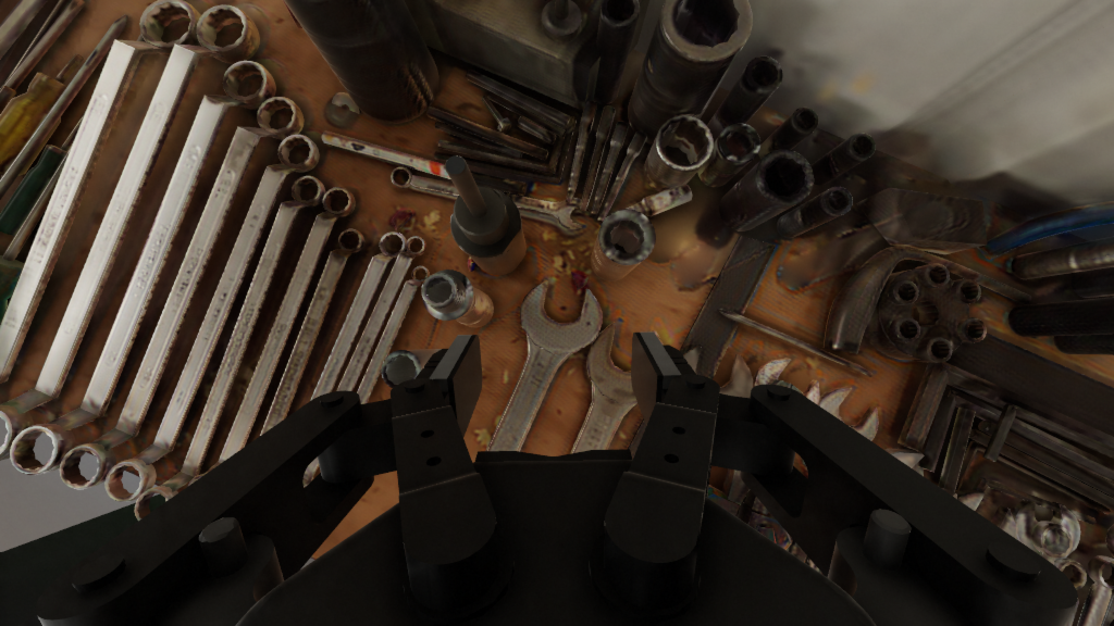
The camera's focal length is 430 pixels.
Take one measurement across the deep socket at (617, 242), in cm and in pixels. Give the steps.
True size ≈ 2.9 cm
Endpoints: (600, 225), (639, 264)
Size in the image = √((639 - 600)² + (264 - 225)²) = 55 px
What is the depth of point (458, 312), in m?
0.207
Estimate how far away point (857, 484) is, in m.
0.074
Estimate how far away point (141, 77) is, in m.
0.295
